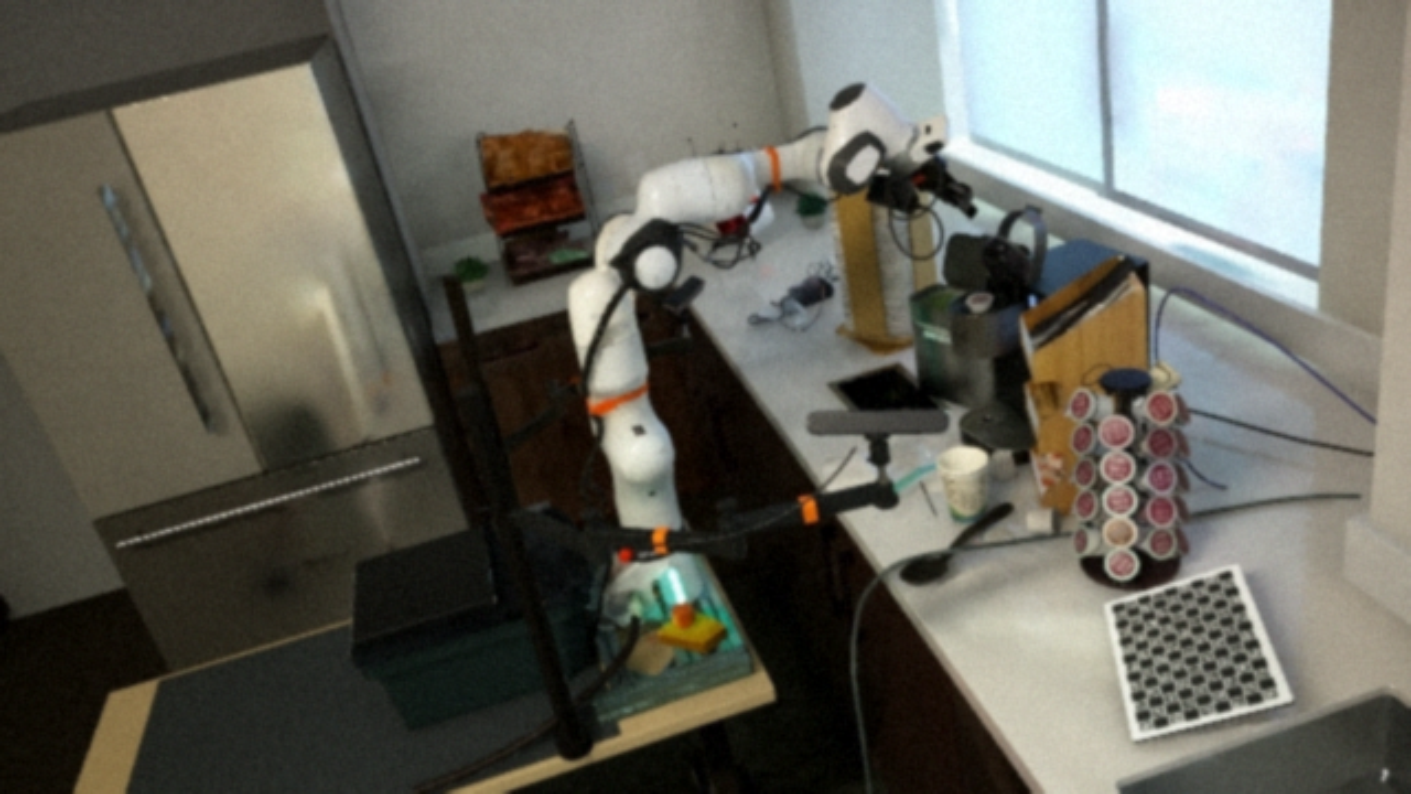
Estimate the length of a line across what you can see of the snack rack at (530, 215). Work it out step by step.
Actual size ~ 48.5 cm
Opposite edges: (522, 132), (550, 277)
Size in the image = sqrt((550 - 522)**2 + (277 - 132)**2) = 148 px
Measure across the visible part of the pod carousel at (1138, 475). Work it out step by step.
Actual size ~ 17.0 cm
Opposite edges: (1069, 480), (1185, 472)
Size in the image = sqrt((1185 - 1069)**2 + (480 - 472)**2) = 116 px
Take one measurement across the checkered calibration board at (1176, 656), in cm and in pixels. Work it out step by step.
Actual size ~ 20.1 cm
Opposite edges: (1118, 671), (1267, 633)
Size in the image = sqrt((1267 - 1118)**2 + (671 - 633)**2) = 154 px
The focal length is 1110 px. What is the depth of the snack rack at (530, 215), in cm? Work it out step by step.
Depth = focal length * actual size / size in the image = 1110 * 48.5 / 148 = 363.8 cm
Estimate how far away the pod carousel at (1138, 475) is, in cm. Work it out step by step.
Depth = focal length * actual size / size in the image = 1110 * 17.0 / 116 = 162.7 cm
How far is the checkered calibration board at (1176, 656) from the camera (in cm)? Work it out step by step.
Depth = focal length * actual size / size in the image = 1110 * 20.1 / 154 = 144.9 cm
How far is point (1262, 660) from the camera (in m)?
1.453
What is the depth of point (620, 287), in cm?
172.2
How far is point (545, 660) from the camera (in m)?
1.713
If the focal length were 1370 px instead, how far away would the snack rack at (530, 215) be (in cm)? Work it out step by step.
Depth = focal length * actual size / size in the image = 1370 * 48.5 / 148 = 449.0 cm
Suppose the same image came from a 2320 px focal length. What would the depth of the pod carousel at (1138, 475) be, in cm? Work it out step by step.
Depth = focal length * actual size / size in the image = 2320 * 17.0 / 116 = 340.0 cm
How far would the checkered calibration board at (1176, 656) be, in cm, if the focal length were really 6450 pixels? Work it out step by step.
Depth = focal length * actual size / size in the image = 6450 * 20.1 / 154 = 841.9 cm
